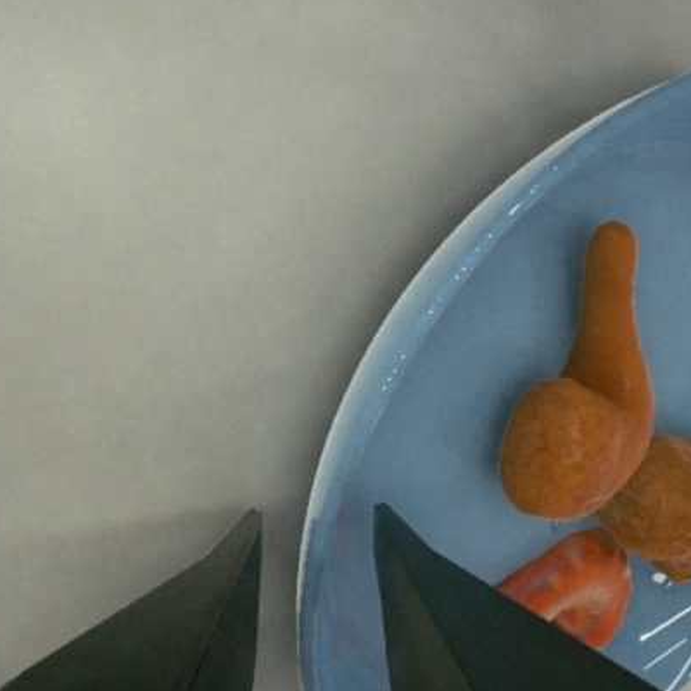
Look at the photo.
Query: For alignment with the orange chicken drumstick at (603, 406), how much vertical motion in the tool frame does the gripper need? I need it in centimeters. Round it. Say it as you would aloud.
Result: Four centimetres up.
Query: how much to nudge the hand left or right for the orange chicken drumstick at (603, 406)
I need it in centimeters. Round it. Say it as you would aloud.
Result: Seven centimetres right.
Query: So if I just push forward from here, do I pass within 1 centimetre of the surface at (429, 510)? True or false?
Result: False.
Query: From the wrist camera's point of view, how high or low is the surface at (548, 583) relative to the gripper's aim? I need it in centimeters. Round it. Say it as you would aloud.
Result: Two centimetres down.
Query: How far ahead of the fingertips, along the approach axis, is the surface at (548, 583)? I need it in centimeters. Round it. Say it as you would aloud.
Result: Five centimetres.
